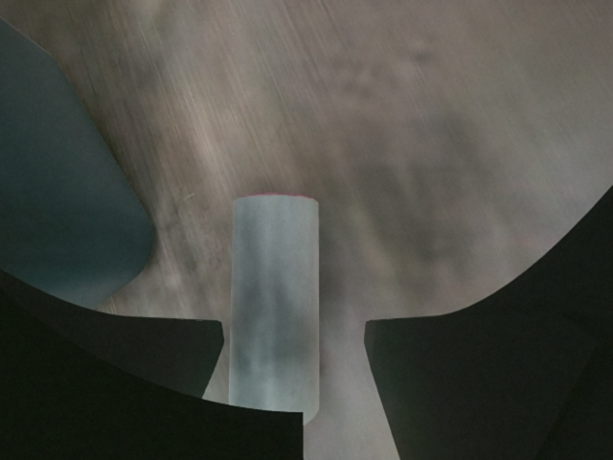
Prompt: Tell which is farther away: the surface at (375, 103) or the white lint roller refill @ (289, 337).
Response: I'd go with the surface at (375, 103).

Prompt: By what amount is the surface at (206, 276) deeper than the surface at (108, 203)?
Response: Around 0.022 m, I think.

Prompt: How far off is the surface at (566, 214) from whoever took this picture?
Response: Estimated at 0.136 m.

Prompt: Find the distance between the surface at (218, 113) and the camera.
Response: Around 0.171 m.

Prompt: what depth is the surface at (519, 71) at
Response: I'd estimate 0.145 m.

Prompt: What's the distance to the surface at (493, 69) from the camera position?
Response: Depth: 0.148 m.

